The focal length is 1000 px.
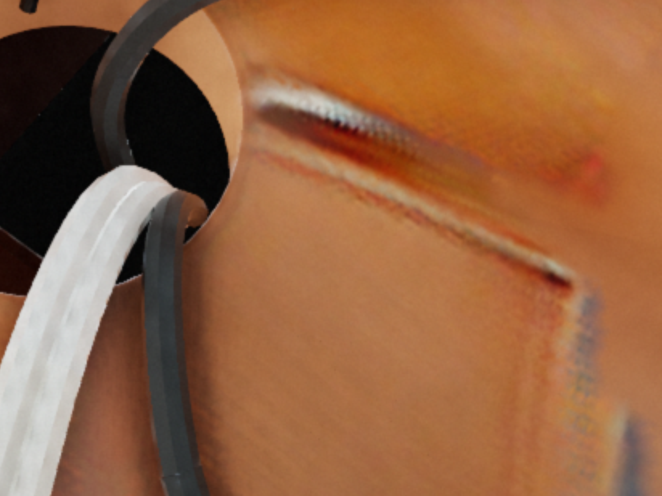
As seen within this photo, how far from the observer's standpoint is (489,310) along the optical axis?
0.144 metres

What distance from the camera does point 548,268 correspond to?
0.483ft

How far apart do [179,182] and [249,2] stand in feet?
0.403

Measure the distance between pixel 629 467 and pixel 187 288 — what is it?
0.067 metres

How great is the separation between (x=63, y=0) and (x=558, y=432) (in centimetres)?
10.5

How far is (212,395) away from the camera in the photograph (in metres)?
0.135

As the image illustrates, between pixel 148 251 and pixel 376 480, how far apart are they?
1.70 inches

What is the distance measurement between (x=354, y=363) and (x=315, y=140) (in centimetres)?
3.3

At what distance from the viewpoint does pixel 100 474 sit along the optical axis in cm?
13.0

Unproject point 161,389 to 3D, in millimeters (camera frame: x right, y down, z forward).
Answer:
(-21, 17, 122)

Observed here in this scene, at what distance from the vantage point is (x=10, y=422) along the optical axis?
0.342 ft

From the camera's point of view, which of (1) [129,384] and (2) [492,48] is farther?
(2) [492,48]

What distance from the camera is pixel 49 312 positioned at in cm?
11.5

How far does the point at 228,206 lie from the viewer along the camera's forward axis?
0.465 ft

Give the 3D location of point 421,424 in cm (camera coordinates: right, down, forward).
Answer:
(1.2, 2.4, 13.9)

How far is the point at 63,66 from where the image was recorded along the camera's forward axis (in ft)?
0.865

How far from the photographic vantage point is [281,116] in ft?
0.480

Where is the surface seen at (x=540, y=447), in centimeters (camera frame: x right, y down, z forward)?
(2.9, 2.8, 14.1)

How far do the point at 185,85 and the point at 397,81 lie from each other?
0.135m
